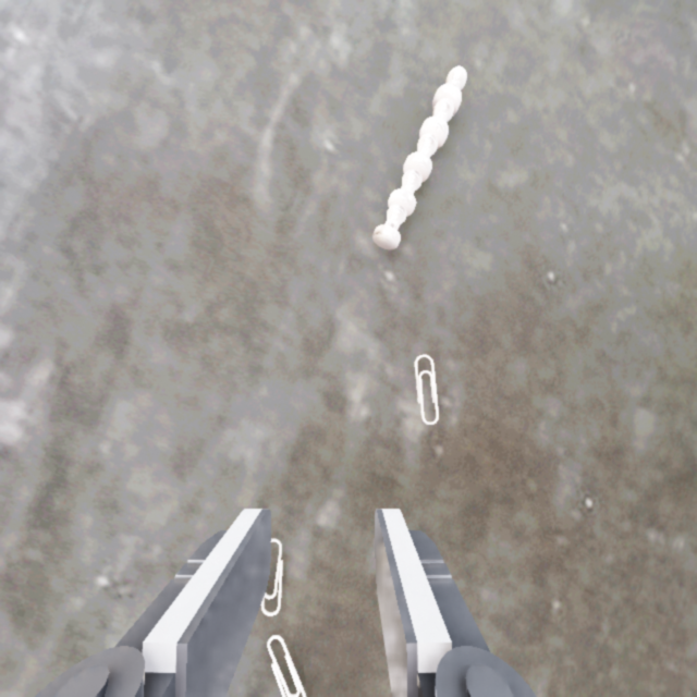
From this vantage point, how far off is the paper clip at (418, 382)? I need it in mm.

104

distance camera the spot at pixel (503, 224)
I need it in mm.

111

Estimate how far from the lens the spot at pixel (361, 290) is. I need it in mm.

110

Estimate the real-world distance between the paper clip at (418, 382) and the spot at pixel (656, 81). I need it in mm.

178

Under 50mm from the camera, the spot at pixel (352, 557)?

no

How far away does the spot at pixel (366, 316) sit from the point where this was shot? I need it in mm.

109

